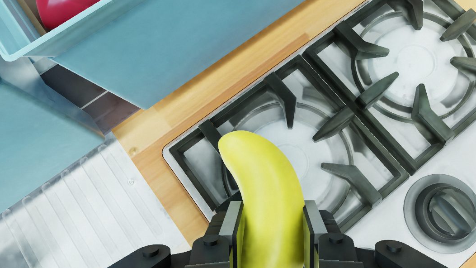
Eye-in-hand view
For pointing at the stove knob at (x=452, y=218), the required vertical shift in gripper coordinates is down.
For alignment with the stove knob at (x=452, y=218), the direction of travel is right.
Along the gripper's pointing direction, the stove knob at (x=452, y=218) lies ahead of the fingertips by 7.2 cm.
